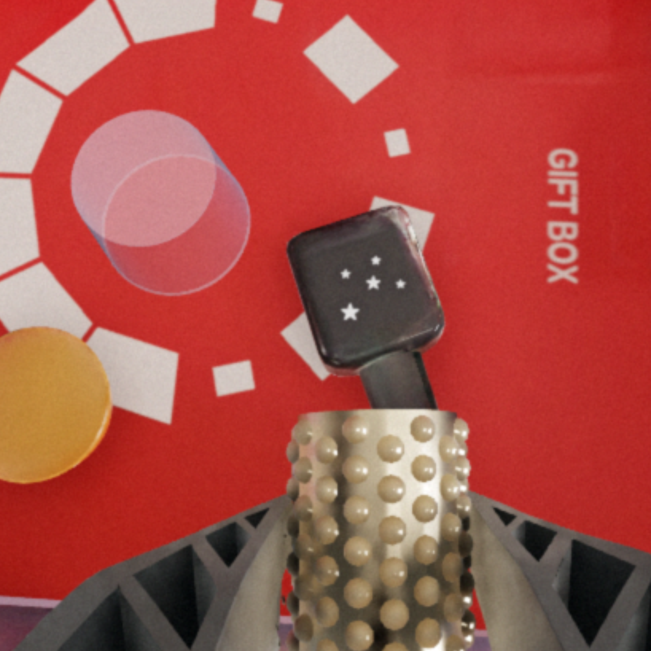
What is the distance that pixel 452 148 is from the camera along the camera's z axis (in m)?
0.229

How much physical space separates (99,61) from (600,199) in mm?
156

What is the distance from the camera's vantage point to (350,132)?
0.232m

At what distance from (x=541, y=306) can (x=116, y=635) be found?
0.164 meters

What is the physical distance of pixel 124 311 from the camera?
0.737ft

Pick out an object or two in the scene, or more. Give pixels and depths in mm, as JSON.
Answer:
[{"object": "clear cylinder", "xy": [174, 193], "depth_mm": 195}, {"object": "black nail polish bottle", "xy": [350, 258], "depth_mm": 203}, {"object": "orange half-dome", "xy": [11, 400], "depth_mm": 202}, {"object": "gold studded cylinder", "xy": [360, 616], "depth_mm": 96}]

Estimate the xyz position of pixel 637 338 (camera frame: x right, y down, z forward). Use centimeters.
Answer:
(8.6, 0.3, 21.3)

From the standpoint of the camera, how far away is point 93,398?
7.92 inches

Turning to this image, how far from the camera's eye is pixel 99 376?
20.2 centimetres

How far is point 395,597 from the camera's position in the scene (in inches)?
3.79

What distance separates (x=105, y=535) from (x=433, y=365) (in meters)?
0.099

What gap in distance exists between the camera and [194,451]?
21.4cm

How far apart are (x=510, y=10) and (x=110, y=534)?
0.190 meters

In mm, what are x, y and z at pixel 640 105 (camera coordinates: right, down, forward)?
(92, -64, 228)

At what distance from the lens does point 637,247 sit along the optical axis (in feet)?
0.718
